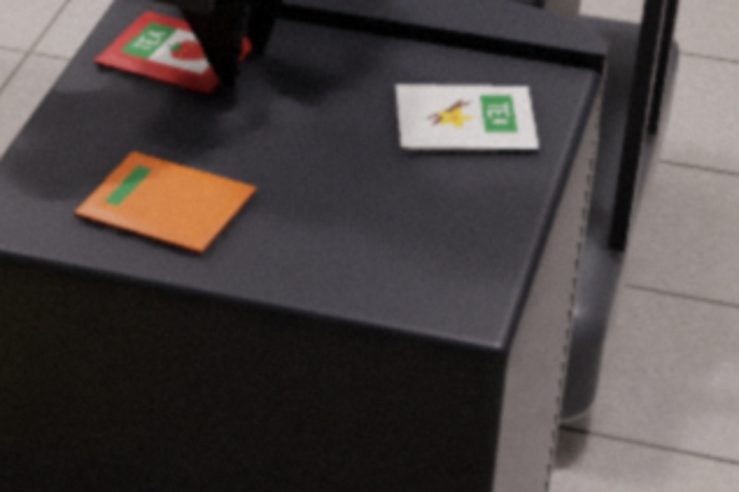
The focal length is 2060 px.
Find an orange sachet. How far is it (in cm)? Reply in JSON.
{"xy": [187, 225], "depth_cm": 106.4}
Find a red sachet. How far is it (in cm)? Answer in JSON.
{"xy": [148, 47], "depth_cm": 119.8}
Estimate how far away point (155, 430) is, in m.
1.099
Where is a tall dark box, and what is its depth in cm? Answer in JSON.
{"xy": [138, 458], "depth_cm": 111.6}
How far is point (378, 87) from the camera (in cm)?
117.8
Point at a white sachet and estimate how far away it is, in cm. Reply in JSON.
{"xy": [474, 124], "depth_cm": 113.8}
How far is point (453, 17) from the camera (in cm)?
121.9
